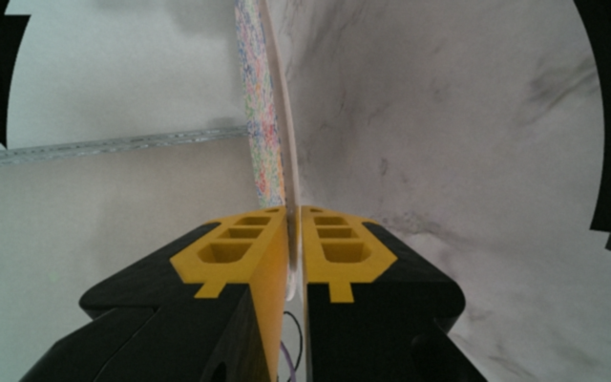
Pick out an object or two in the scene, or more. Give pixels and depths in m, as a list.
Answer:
- large colourful speckled plate (246, 30): 0.163 m

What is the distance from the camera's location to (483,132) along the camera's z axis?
8.9 cm

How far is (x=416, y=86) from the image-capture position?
112 mm

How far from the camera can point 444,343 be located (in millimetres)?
26

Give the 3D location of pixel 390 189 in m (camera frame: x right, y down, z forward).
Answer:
(0.064, -0.001, 0.147)

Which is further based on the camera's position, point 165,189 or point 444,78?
point 165,189

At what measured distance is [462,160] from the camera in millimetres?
99

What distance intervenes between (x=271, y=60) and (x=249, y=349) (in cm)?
7.7

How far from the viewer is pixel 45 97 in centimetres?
42.7

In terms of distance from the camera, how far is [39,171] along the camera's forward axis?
0.534 m

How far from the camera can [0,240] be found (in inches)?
18.44

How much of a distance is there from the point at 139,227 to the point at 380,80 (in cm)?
68.2

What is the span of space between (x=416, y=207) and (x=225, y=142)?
2.300 feet

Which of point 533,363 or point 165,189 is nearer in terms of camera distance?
point 533,363

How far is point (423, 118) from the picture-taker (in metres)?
0.113

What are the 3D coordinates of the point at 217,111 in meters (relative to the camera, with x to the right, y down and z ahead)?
(-0.275, -0.248, 0.616)

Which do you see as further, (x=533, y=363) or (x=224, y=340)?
(x=533, y=363)

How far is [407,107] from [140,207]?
70.3cm
